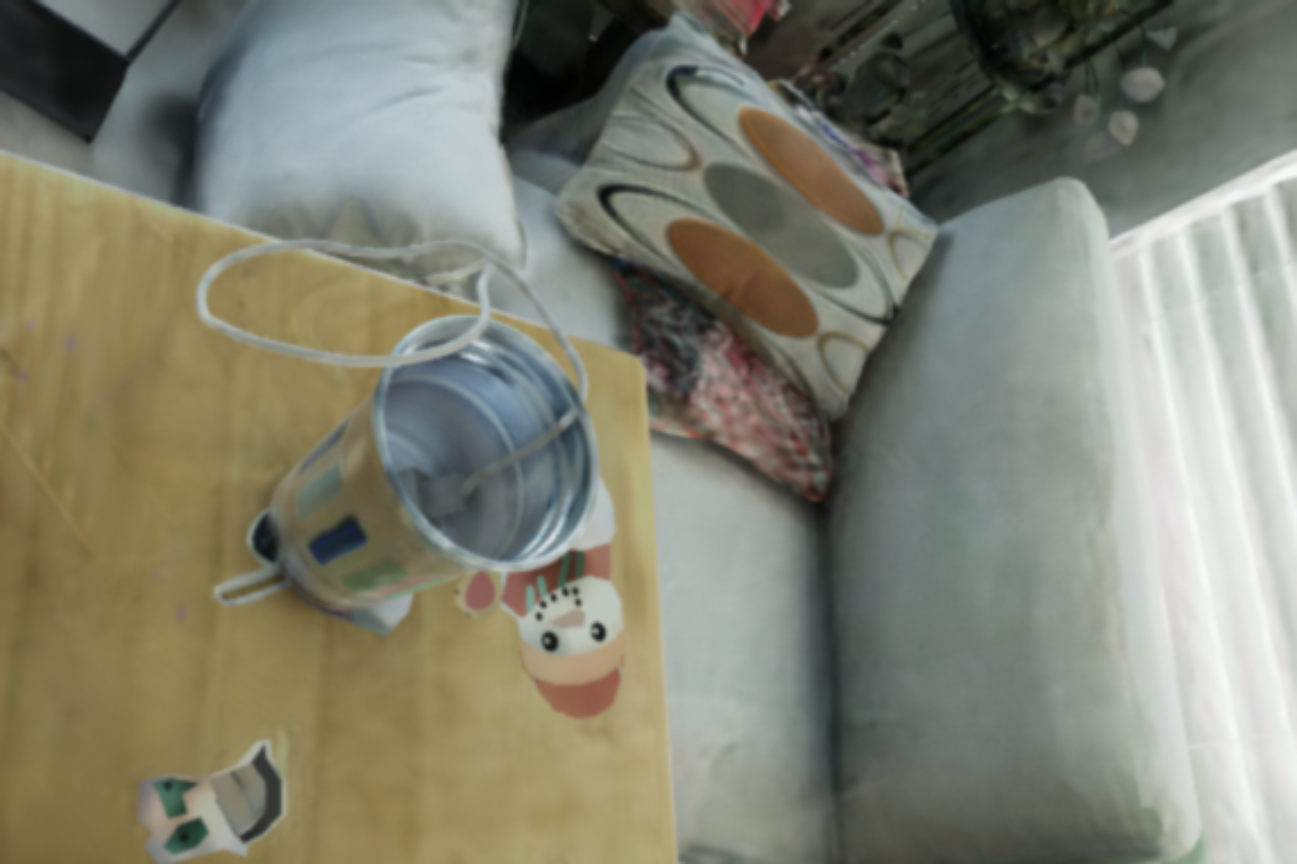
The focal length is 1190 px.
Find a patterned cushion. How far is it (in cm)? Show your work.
Location: (706, 137)
Endpoints: (610, 111), (895, 314)
Size in the image = √((895 - 610)² + (314 - 111)²) = 350 px
Physical size ≈ 45.4 cm
Distance from the camera = focal length × physical size / size in the image = 1190 × 45.4 / 350 = 154.4 cm
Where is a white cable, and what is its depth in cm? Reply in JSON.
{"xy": [484, 280], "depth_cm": 47.3}
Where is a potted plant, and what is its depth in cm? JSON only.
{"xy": [1035, 21], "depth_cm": 150.9}
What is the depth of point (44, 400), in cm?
46.5
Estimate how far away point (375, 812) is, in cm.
49.2
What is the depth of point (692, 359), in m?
1.429
